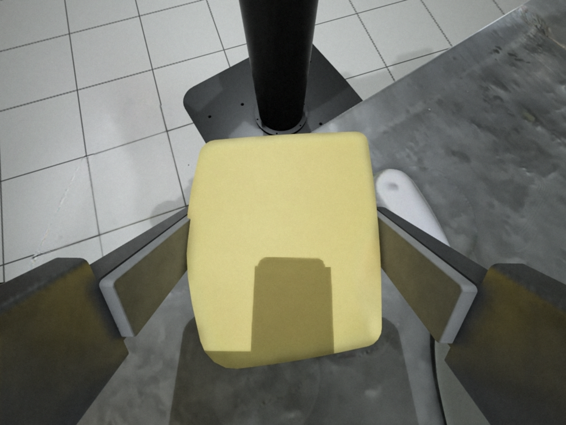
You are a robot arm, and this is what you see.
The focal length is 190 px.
Which is nearest the camera out of the yellow cheese block at <258, 250> and pixel <435, 344>? -> the yellow cheese block at <258, 250>
How much deeper does pixel <327, 92> sit in the image than pixel <335, 153>? -> 62.0 centimetres
I'm checking: pixel <372, 195> further than 5 centimetres from the camera? Write 1 for yes and 0 for no. -> 1
